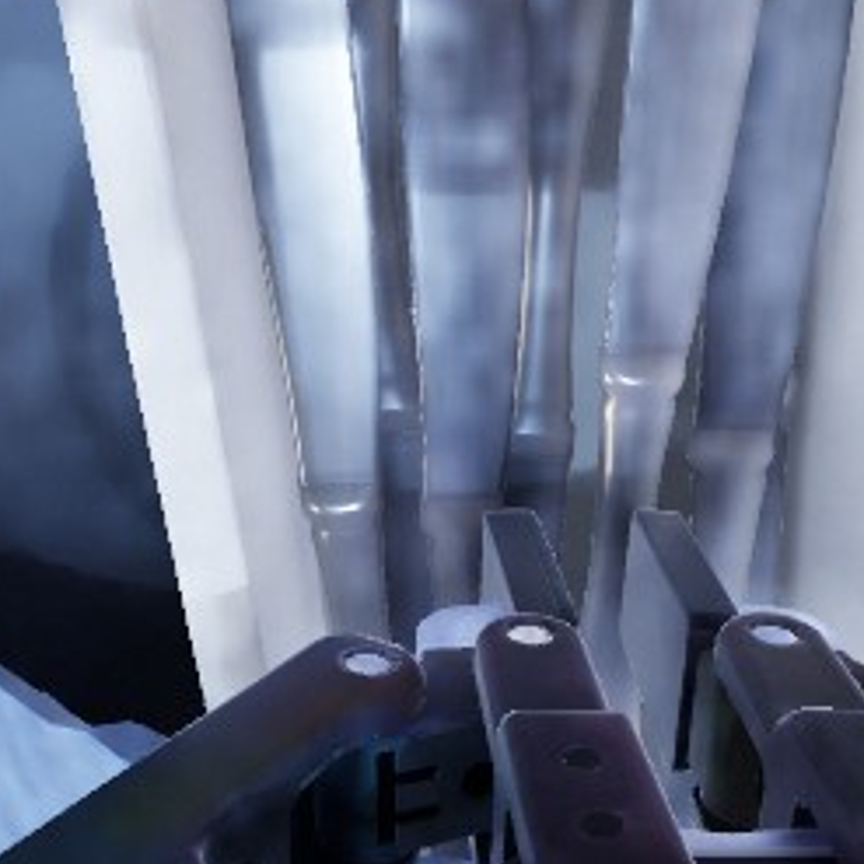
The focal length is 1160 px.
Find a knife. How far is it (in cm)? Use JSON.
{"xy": [281, 78], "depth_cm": 14.9}
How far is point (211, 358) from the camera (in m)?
0.133
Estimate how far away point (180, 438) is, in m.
0.135
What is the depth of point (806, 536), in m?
0.183
